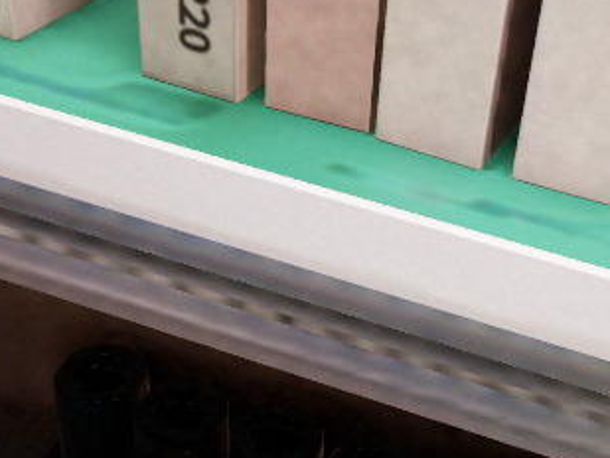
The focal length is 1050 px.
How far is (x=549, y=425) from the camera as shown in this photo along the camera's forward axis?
22.0 centimetres

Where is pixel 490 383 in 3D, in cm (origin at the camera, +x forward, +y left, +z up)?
(22.3, -4.0, -3.3)

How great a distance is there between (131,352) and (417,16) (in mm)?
419

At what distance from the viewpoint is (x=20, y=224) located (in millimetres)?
263

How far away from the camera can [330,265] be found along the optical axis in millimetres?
210

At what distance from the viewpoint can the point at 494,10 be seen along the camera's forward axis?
0.637 feet

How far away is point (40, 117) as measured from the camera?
0.732 ft

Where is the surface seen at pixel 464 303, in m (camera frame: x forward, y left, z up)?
(0.200, -0.031, -0.014)

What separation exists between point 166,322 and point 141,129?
0.054m

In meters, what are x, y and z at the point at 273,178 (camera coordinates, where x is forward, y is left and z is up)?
(0.206, 0.006, 0.010)

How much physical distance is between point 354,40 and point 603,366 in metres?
0.082

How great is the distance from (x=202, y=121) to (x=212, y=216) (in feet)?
0.070

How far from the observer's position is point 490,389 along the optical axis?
222mm

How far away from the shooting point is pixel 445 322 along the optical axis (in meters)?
0.218

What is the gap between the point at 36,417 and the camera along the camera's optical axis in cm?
65.5

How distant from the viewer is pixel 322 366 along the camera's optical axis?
240 mm

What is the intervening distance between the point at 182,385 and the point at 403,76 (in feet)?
1.266
